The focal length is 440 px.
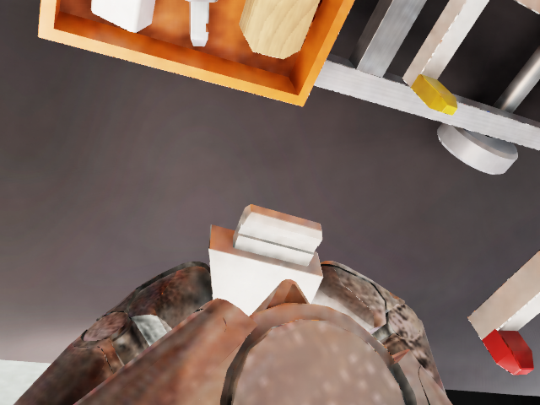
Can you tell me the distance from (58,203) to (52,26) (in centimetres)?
13.6

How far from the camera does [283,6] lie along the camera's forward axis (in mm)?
149

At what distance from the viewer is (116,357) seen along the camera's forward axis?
0.315ft

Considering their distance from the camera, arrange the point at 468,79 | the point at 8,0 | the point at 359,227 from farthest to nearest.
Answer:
the point at 359,227
the point at 468,79
the point at 8,0

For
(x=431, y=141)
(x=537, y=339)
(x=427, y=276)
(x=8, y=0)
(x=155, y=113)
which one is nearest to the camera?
(x=8, y=0)

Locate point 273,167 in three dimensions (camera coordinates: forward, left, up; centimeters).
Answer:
(26.2, -0.2, 2.1)

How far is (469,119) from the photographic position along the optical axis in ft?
0.724

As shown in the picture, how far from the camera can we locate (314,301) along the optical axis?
0.385 feet

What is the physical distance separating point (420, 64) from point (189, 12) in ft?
0.268

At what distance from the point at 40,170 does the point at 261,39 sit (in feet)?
0.470

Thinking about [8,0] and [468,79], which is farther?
[468,79]

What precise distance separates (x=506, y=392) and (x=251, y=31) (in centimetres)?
67.8

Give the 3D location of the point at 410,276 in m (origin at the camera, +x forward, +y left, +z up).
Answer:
(0.373, -0.118, -0.062)

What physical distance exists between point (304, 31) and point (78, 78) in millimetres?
109

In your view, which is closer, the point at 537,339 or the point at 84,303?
the point at 84,303

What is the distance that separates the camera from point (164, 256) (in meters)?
0.293

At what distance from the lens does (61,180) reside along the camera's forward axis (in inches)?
9.30

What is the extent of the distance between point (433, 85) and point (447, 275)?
27.6 cm

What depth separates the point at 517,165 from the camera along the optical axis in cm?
30.9

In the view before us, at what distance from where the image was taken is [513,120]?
228 millimetres

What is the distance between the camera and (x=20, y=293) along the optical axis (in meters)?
0.286

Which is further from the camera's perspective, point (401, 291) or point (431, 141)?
point (401, 291)

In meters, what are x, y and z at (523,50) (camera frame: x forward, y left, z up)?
(0.245, -0.140, 0.084)
